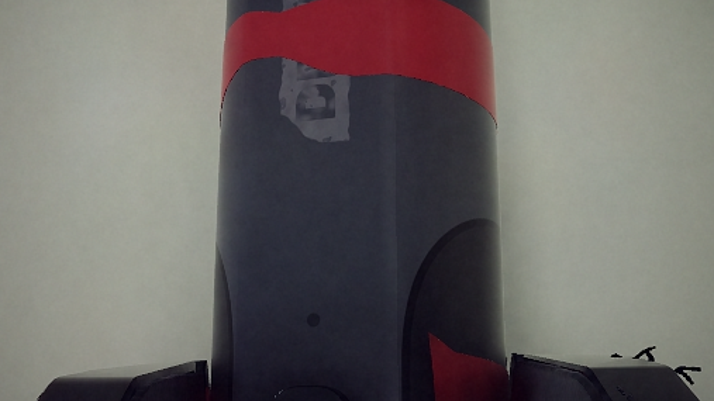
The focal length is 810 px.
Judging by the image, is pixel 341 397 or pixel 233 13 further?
pixel 233 13

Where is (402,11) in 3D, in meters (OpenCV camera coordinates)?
(0.005, -0.020, 0.088)

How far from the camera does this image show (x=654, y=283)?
144mm

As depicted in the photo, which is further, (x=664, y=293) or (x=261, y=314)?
(x=664, y=293)

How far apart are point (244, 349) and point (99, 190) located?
0.373 feet

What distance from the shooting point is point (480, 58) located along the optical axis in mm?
95

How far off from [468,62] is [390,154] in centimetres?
1.7

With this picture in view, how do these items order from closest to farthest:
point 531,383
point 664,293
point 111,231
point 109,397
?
1. point 109,397
2. point 531,383
3. point 664,293
4. point 111,231

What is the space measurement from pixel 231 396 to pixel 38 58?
148 mm

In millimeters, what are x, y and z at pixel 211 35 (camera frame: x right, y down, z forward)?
(-34, -38, 189)

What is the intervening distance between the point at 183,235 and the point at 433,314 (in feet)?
0.342

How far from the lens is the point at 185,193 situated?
0.583 ft

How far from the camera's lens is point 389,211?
0.082 meters

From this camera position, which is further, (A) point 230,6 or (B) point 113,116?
(B) point 113,116

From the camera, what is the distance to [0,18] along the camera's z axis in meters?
0.210

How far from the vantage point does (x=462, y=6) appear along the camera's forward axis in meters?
0.094

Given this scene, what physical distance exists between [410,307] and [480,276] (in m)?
0.011

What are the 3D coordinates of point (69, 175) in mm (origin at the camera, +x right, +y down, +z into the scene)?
(-67, -6, 188)

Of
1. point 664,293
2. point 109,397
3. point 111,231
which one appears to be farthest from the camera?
point 111,231

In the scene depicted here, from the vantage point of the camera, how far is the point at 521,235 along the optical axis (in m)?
0.153

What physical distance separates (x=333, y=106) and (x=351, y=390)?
0.030 metres

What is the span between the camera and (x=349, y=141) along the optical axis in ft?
0.279

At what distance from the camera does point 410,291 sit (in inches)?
3.16
